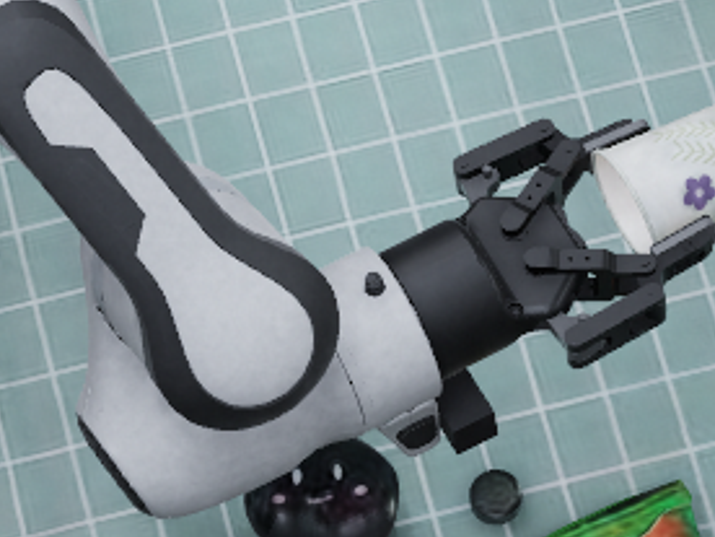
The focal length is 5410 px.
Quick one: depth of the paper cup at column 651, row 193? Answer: roughly 9.3 ft
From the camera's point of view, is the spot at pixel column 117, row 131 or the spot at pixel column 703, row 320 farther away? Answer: the spot at pixel column 703, row 320
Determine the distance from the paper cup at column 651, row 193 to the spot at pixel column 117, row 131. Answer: roughly 1.1 ft
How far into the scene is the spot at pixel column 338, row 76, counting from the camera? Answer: roughly 10.6 ft
